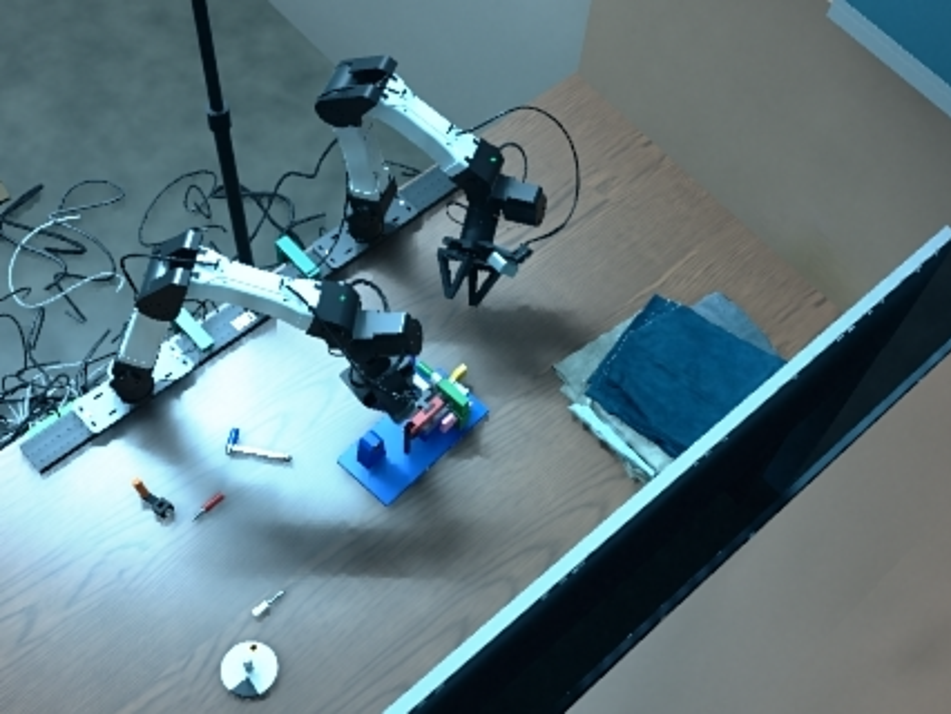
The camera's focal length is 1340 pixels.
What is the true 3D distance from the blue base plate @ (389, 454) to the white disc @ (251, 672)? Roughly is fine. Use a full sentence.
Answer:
The distance from the blue base plate @ (389, 454) to the white disc @ (251, 672) is 0.4 m.
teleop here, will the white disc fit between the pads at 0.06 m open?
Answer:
no
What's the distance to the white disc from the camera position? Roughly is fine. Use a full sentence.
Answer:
As far as I can tell, the white disc is 2.1 m from the camera.
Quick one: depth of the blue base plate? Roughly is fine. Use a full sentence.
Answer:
The distance from the camera to the blue base plate is 2.3 m.
